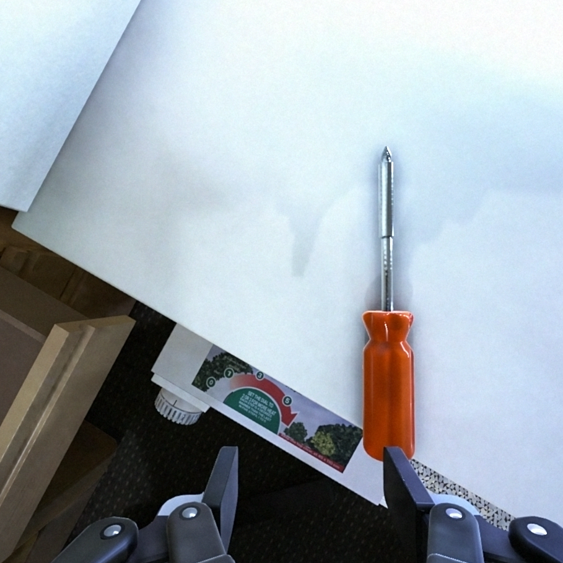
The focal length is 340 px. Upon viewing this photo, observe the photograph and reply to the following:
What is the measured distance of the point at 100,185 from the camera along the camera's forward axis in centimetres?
24.7

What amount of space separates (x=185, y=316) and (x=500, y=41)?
28.0 cm

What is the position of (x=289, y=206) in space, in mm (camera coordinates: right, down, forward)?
(6, -51, 235)

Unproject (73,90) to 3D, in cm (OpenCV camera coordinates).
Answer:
(-14.2, -13.0, 23.8)

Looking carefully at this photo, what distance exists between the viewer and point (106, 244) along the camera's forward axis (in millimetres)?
245

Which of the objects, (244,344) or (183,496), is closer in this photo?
(183,496)

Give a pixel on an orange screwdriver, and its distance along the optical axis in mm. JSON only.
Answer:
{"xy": [388, 338], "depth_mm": 201}

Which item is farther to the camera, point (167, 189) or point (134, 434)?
point (134, 434)

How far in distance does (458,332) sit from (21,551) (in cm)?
95.9

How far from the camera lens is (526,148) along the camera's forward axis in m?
0.223

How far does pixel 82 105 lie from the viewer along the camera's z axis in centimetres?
25.0

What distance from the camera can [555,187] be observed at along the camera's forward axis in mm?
220

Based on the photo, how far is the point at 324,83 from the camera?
236 mm

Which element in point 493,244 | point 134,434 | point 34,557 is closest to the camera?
point 493,244

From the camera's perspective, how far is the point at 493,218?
0.731 feet

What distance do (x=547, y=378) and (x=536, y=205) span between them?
0.365 feet

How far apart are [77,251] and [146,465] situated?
0.992 m

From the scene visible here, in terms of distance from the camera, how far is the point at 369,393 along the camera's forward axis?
0.205 meters
